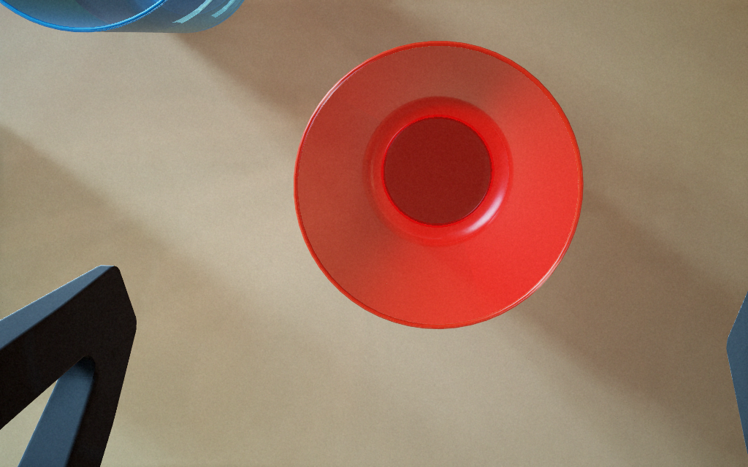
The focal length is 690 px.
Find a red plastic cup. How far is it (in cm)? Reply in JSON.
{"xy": [467, 220], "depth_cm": 26.9}
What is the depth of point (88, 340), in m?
0.10
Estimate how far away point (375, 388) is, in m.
0.28
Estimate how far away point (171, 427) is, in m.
0.29
